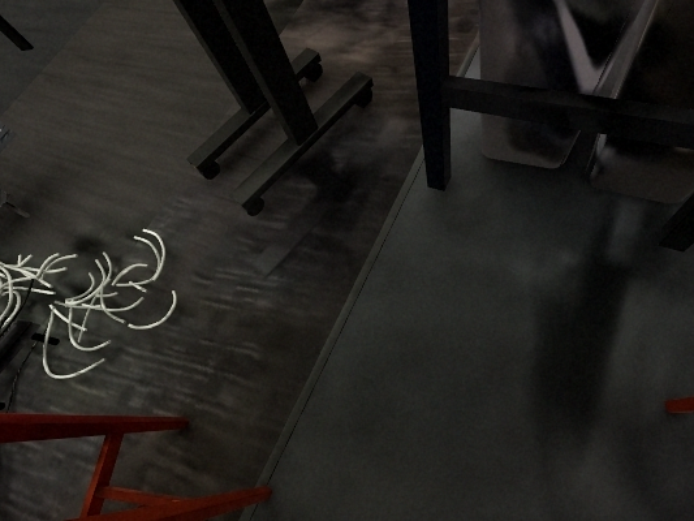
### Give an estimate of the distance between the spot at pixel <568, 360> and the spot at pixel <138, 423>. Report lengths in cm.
roughly 86.2 cm

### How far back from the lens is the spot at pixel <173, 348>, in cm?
Looks like 103.2 cm.

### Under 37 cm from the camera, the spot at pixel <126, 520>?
No

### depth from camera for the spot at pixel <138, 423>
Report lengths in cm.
The depth is 78.0 cm.

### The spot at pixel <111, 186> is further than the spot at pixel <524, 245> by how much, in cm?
The gap is 44.6 cm.

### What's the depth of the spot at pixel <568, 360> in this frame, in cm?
It's 79.3 cm away.

